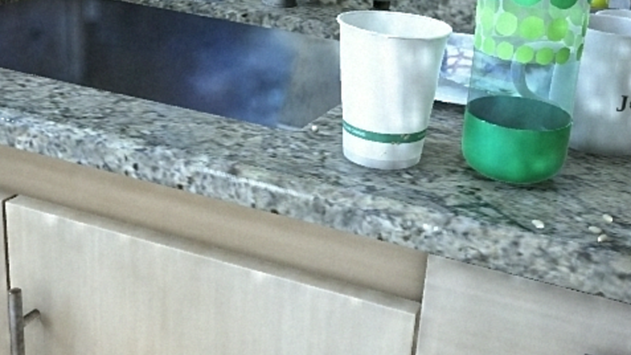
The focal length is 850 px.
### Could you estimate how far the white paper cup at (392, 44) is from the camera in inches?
24.1 inches

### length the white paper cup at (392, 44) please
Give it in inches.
5.1 inches

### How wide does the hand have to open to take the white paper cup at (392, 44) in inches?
2.9 inches

